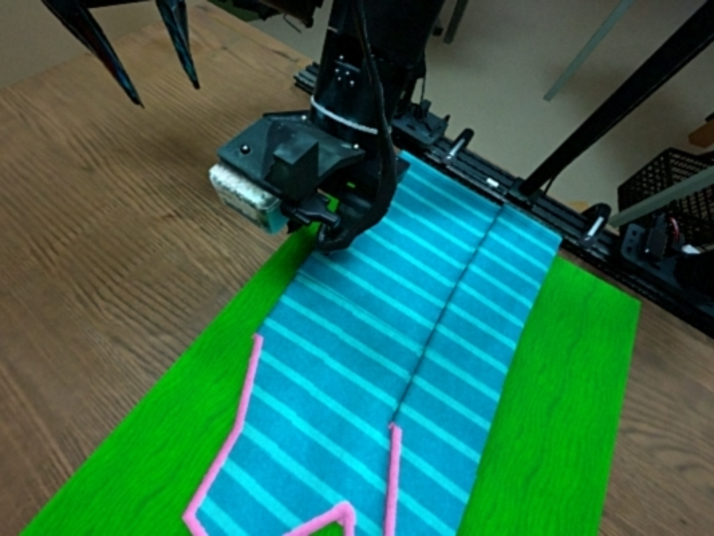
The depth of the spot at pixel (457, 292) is 26.6 cm.
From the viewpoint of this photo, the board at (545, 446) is 23.1 cm away.
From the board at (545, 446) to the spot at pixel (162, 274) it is 45.0 cm.
